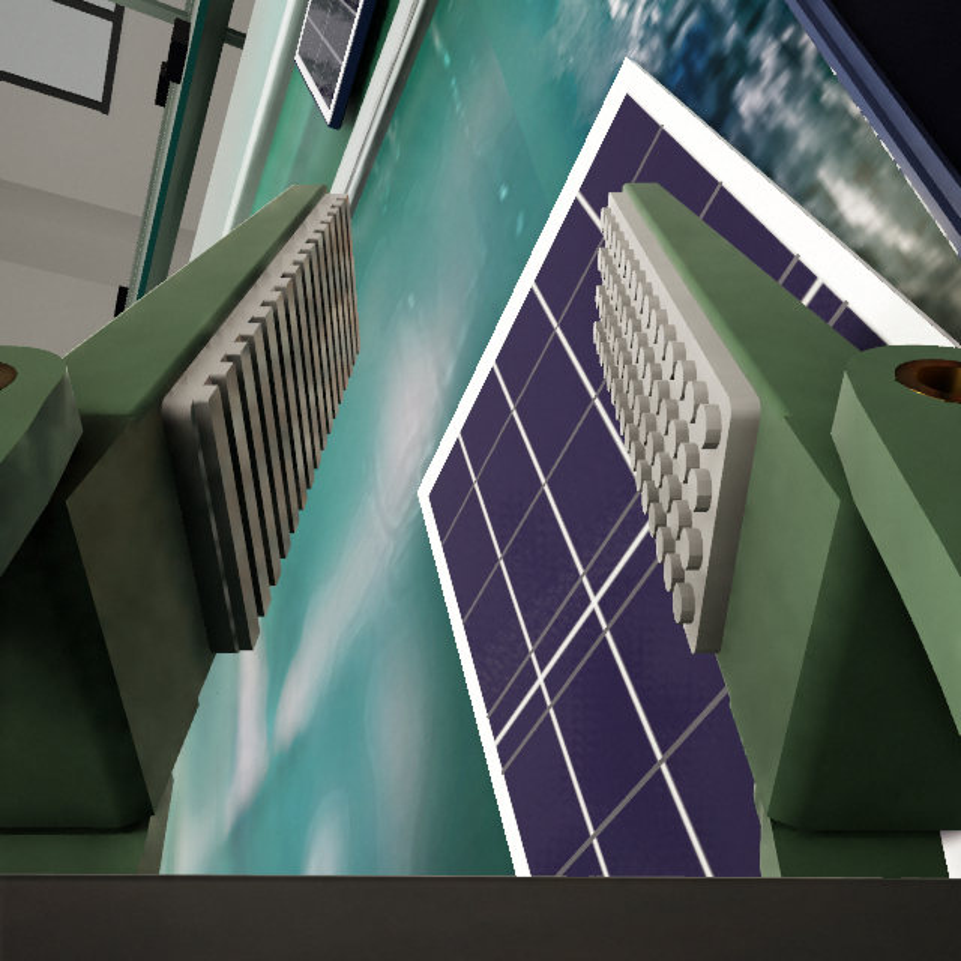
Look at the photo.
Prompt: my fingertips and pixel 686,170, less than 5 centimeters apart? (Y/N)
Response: N

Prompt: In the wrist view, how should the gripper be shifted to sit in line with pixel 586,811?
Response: 2 centimeters to the right and 12 centimeters down

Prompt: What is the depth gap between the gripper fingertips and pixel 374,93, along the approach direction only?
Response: about 35 centimeters

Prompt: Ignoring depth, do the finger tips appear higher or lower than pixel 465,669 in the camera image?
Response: higher

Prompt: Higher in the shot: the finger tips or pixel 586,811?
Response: the finger tips

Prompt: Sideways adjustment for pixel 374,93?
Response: 5 centimeters to the left

